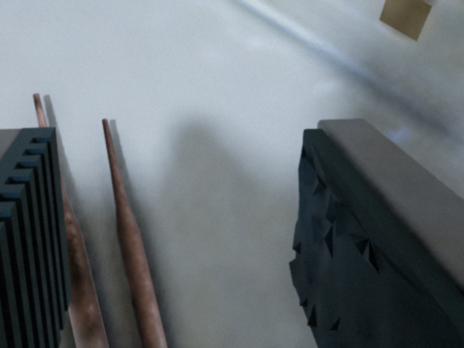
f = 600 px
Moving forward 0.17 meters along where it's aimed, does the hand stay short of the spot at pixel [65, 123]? No
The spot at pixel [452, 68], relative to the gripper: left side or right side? Right
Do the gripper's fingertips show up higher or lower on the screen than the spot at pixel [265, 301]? Higher
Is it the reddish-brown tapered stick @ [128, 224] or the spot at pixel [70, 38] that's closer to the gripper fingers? The reddish-brown tapered stick @ [128, 224]
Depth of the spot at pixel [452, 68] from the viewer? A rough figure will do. 0.12 meters
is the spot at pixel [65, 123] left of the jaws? Yes
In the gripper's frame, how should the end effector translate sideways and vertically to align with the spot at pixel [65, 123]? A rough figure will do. Left: 0.03 meters, down: 0.01 meters
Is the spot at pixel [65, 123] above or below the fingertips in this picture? Above
